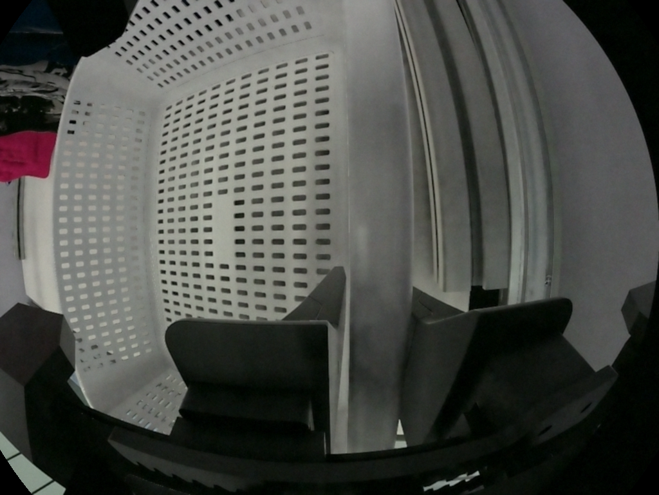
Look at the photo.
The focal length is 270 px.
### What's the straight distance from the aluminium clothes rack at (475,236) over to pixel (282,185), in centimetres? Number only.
13.7

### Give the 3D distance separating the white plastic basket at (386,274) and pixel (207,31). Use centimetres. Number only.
20.5

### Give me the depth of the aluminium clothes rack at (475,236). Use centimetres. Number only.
13.6

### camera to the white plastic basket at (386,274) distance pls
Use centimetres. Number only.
5.7

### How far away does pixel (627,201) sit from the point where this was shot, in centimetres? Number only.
9.4

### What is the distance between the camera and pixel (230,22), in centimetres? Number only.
12.9

